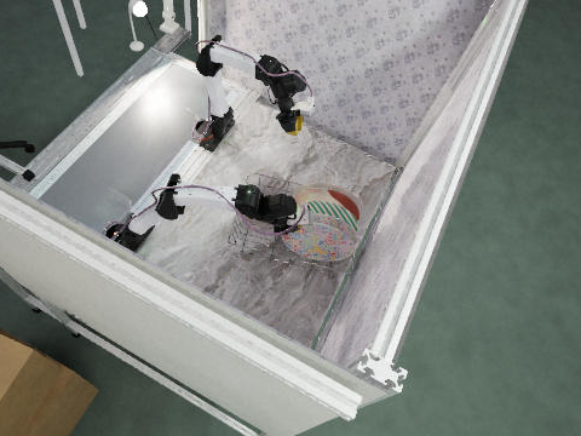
Operator: When you look at this picture and think about how far things are from the camera, which would you say is nearer, the spot at (377, 147) or the spot at (340, 276)?
Robot: The spot at (340, 276) is the nearer one.
Operator: Camera-to-spot at (527, 326) range (meters)?
Robot: Maybe 2.56 metres.
Operator: How far away does the multicoloured patterned plate at (320, 237) sit from the point where this was shot (meters)?
Robot: Roughly 1.51 metres from the viewpoint.
Operator: Give the depth of the spot at (18, 361) relative to the camera. In meters, please.
Robot: The camera is 1.35 metres from the spot at (18, 361).
Operator: Check: the spot at (212, 228) nearer than 2.8 metres to camera? Return a boolean.
Robot: true
Operator: If you stretched a string from the spot at (321, 165) straight to the multicoloured patterned plate at (320, 237), how long would it be (meters)?
Robot: It's about 0.50 metres.
Operator: ok so the spot at (321, 165) and the spot at (47, 377), which one is further away from the camera in this shot
Robot: The spot at (321, 165) is deeper.
Operator: Not the pixel distance, the real one: how far is the spot at (527, 326) from the spot at (47, 377) (meters)?
Robot: Just about 2.41 metres.
